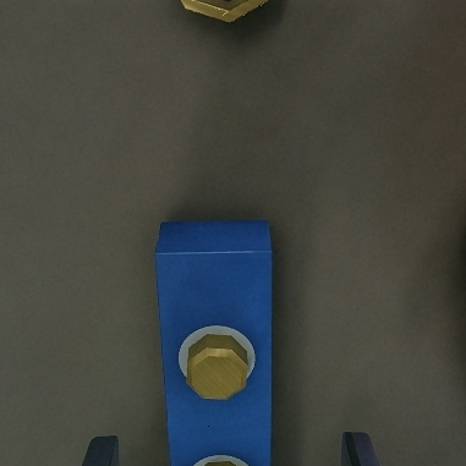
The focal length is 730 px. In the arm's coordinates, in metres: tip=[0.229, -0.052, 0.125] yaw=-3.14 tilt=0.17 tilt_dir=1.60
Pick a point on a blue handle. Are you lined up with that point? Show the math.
Blue handle: pixel (220, 295)
Spot straight below the gripper: (230, 398)
Gap right in the picture ≈ -0.002 m
Gap up in the picture ≈ 0.033 m
Picture right, in the arm's axes = (cos(yaw), sin(yaw)) = (cos(-3.14), sin(-3.14)) = (-1.000, -0.002)
Picture up, in the arm's axes = (-sin(yaw), cos(yaw)) = (0.002, -1.000)
Move = gap right × picture right + gap up × picture up = -0.002 × (-1.000, -0.002) + 0.033 × (0.002, -1.000) = (0.002, -0.033) m
New position = tip + move = (0.229, -0.052) + (0.002, -0.033) = (0.231, -0.085) m
Distance to move = √(0.002² + (-0.033)²) = 0.033 m
Lined up (within 0.02 m)? 0.033 ≥ 0.02, so no
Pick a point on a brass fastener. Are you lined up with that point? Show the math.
Brass fastener: pixel (207, 372)
Spot straight below the gripper: (230, 398)
Gap right in the picture ≈ -0.006 m
Gap up in the picture ≈ 0.015 m
Picture right, in the arm's axes = (cos(yaw), sin(yaw)) = (cos(-3.14), sin(-3.14)) = (-1.000, -0.002)
Picture up, in the arm's axes = (-sin(yaw), cos(yaw)) = (0.002, -1.000)
Move = gap right × picture right + gap up × picture up = -0.006 × (-1.000, -0.002) + 0.015 × (0.002, -1.000) = (0.006, -0.015) m
New position = tip + move = (0.229, -0.052) + (0.006, -0.015) = (0.235, -0.067) m
Distance to move = √(0.006² + (-0.015)²) = 0.016 m
Lined up (within 0.02 m)? 0.016 < 0.02, so yes
